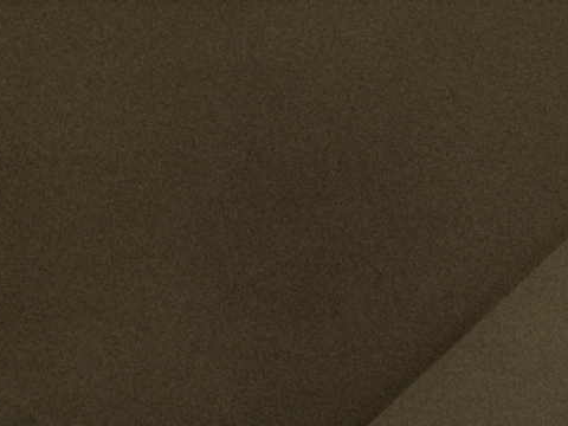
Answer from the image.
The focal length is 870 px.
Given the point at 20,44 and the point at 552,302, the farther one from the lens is the point at 552,302.
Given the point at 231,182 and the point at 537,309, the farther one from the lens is the point at 537,309.
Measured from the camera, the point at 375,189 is 12 centimeters away.
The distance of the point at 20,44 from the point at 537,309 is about 15 centimeters.
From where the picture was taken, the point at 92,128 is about 11 centimeters away.
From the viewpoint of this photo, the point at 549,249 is 12 centimeters away.
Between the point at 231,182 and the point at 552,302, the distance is 13 centimeters.
